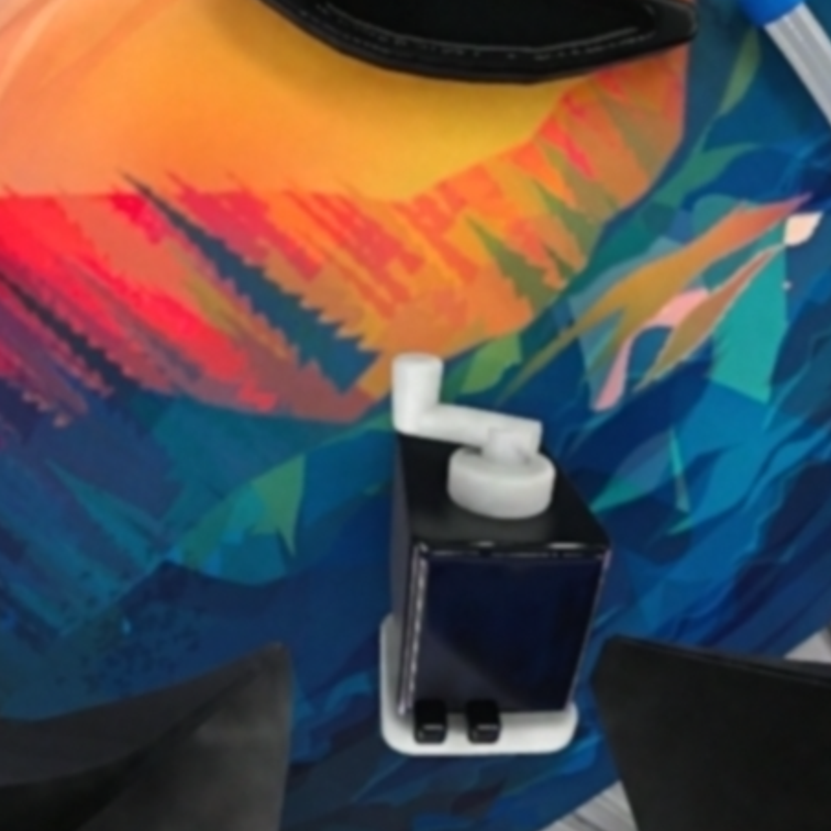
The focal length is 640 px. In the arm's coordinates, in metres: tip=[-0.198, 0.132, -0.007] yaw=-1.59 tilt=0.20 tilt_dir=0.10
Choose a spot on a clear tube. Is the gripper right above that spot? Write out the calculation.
Clear tube: pixel (809, 54)
Spot straight below the gripper: (432, 564)
Gap right in the image ≈ 0.123 m
Gap up in the image ≈ 0.137 m
Image right, in the arm's axes = (cos(yaw), sin(yaw)) = (cos(-1.59), sin(-1.59)) = (-0.019, -1.000)
Image up, in the arm's axes = (-sin(yaw), cos(yaw)) = (1.000, -0.019)
Move = gap right × image right + gap up × image up = 0.123 × (-0.019, -1.000) + 0.137 × (1.000, -0.019) = (0.135, -0.126) m
Goal = tip + move = (-0.198, 0.132) + (0.135, -0.126) = (-0.063, 0.006) m
Length of the move = √(0.135² + (-0.126)²) = 0.185 m
Lined up (within 0.02 m)? 0.185 ≥ 0.02, so no
